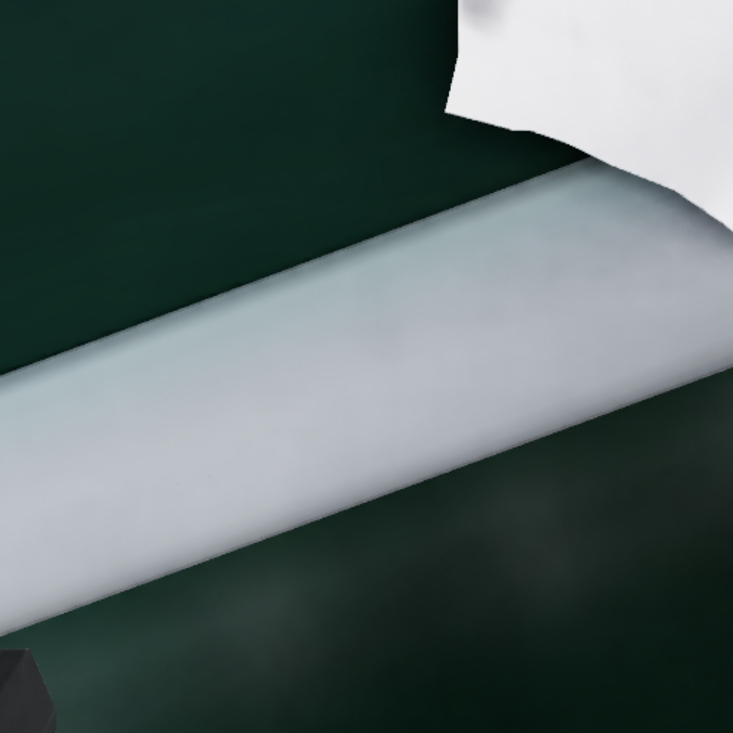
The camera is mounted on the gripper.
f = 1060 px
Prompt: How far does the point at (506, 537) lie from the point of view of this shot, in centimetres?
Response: About 18.4 cm

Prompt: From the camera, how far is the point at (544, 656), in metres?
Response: About 0.183 m

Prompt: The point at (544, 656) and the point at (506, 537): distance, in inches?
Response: About 0.9 in

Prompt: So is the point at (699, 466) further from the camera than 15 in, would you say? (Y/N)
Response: N

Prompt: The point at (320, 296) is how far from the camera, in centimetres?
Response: About 18.6 cm

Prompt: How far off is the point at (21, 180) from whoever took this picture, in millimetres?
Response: About 203 mm

